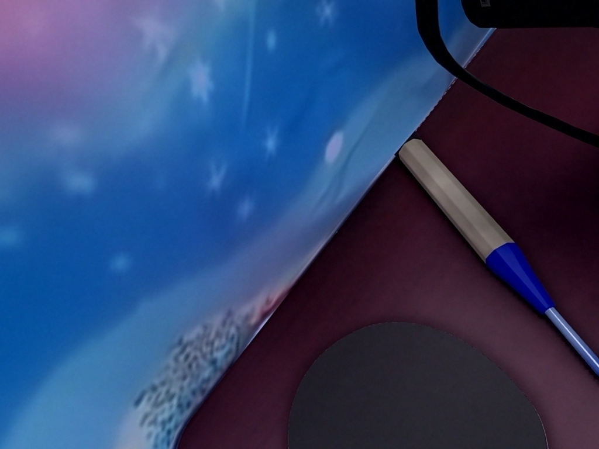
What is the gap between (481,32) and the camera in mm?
354

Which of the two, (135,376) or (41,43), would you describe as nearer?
(41,43)

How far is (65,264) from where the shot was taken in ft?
0.627

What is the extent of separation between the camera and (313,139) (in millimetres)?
272

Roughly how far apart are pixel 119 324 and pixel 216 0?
0.184 meters

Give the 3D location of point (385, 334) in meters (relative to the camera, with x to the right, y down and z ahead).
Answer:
(0.063, 0.081, 0.314)

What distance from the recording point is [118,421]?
28.0 cm

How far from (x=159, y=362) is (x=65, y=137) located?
195 mm

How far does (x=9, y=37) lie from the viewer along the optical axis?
4.91 inches

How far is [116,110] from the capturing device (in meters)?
0.159

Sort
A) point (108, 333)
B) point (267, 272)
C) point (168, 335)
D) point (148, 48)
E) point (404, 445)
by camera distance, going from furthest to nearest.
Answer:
1. point (267, 272)
2. point (168, 335)
3. point (404, 445)
4. point (108, 333)
5. point (148, 48)

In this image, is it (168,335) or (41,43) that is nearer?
(41,43)

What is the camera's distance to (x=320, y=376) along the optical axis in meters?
0.317

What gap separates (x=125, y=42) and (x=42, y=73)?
3.2 cm

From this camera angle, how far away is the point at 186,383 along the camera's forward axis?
12.96 inches

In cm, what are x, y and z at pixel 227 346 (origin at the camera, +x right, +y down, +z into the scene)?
(-6.0, 10.2, 35.4)

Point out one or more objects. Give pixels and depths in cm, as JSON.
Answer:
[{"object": "badminton racket", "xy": [448, 190], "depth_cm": 34.4}]

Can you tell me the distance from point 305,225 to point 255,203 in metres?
0.075
